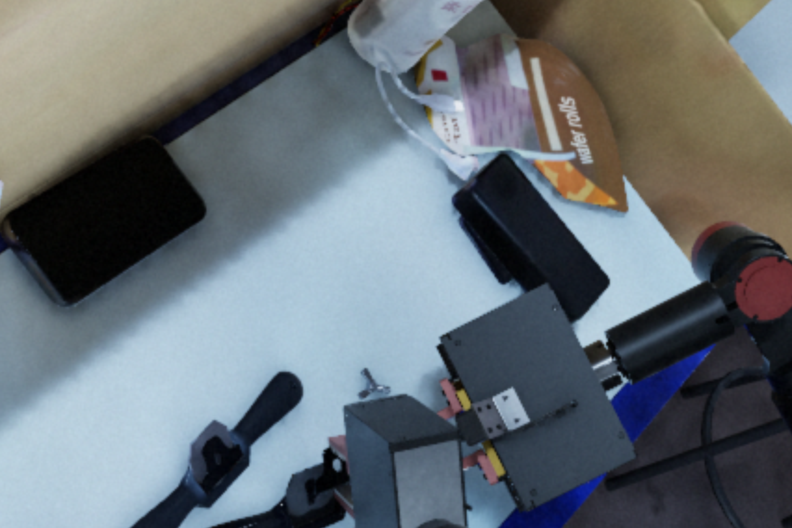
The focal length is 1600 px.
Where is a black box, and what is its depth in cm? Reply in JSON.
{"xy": [551, 257], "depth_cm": 131.4}
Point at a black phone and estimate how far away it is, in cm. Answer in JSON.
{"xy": [75, 214], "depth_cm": 109.7}
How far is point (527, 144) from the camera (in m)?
1.380
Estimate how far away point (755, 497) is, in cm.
256.3
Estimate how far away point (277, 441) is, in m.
1.137
